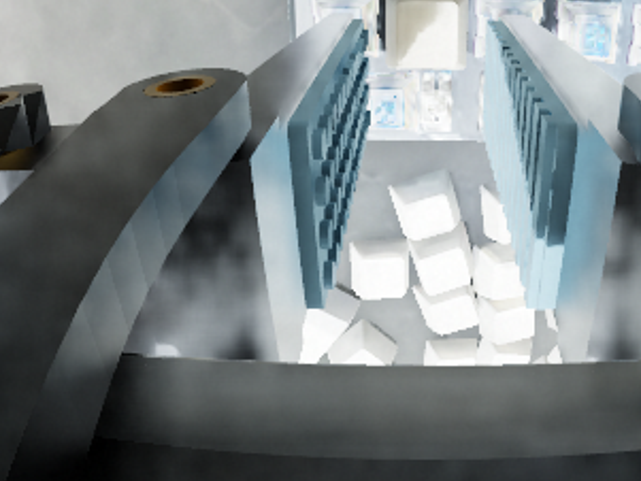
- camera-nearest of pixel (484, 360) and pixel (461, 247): Pixel (461, 247)
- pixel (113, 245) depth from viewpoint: 2.6 centimeters
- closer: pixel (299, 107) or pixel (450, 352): Pixel (299, 107)
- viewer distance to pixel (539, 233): 5.9 centimeters
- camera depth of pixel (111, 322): 2.5 centimeters
